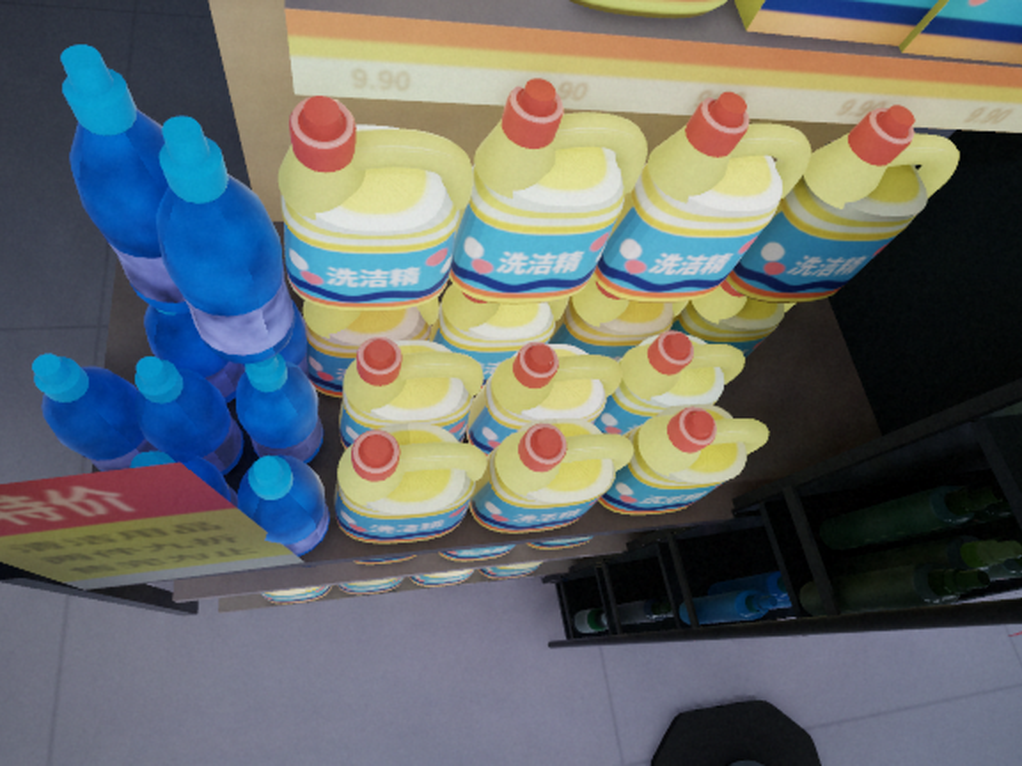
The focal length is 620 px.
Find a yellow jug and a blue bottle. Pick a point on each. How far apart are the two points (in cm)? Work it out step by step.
Yellow jug: pixel (364, 197), depth ≈ 43.3 cm
Blue bottle: pixel (270, 426), depth ≈ 58.5 cm
Gap in the image plane ≈ 20.8 cm
Depth gap = 58.5 − 43.3 = 15.2 cm
Total distance = √(gap in the image plane² + depth gap²) = √(20.8² + 15.2²) = 25.8 cm
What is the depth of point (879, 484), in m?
0.77
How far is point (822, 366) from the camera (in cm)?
90.9
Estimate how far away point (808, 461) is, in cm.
83.9
